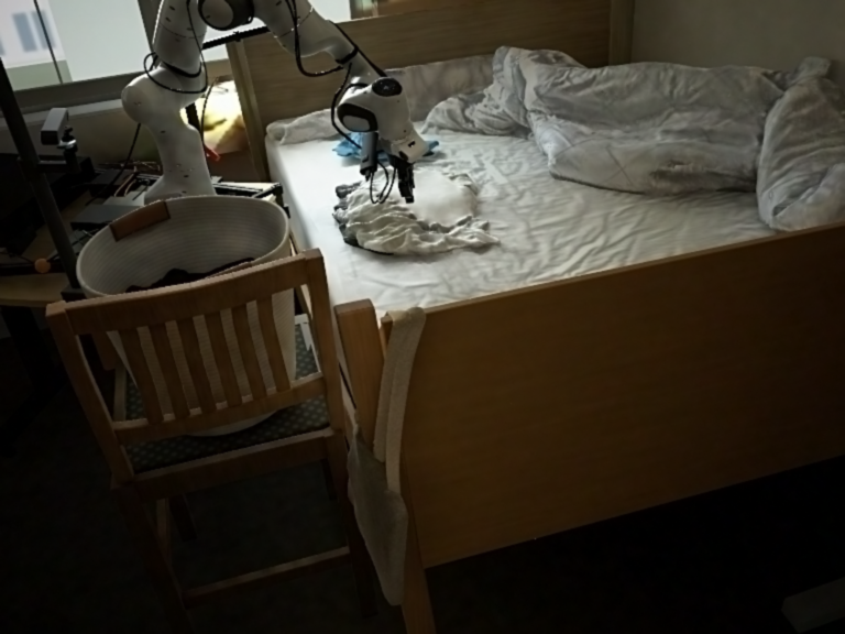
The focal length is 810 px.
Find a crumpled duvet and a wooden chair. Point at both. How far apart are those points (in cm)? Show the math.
Crumpled duvet: pixel (613, 140), depth ≈ 248.5 cm
Wooden chair: pixel (306, 422), depth ≈ 172.6 cm
Difference in the image plane ≈ 113.3 cm
Depth difference = 248.5 − 172.6 = 75.9 cm
Distance = √(difference in the image plane² + depth difference²) = √(113.3² + 75.9²) = 136.4 cm
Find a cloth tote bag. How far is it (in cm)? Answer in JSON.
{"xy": [381, 522], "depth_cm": 144.6}
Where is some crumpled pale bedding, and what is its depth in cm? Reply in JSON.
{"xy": [325, 127], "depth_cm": 291.6}
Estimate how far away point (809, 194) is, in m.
2.054
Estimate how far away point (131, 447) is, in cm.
169.4
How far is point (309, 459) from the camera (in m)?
1.712
